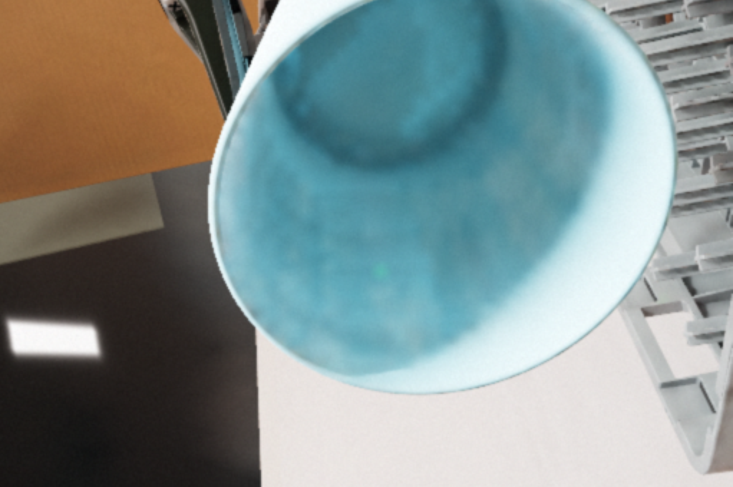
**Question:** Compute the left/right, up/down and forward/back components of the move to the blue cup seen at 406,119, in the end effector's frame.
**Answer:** right 1.1 inches, up 0.9 inches, forward 5.3 inches

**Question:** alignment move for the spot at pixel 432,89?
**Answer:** right 1.3 inches, up 1.2 inches

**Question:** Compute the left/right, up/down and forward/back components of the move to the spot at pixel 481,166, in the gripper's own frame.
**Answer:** right 1.7 inches, up 0.6 inches, forward 4.6 inches

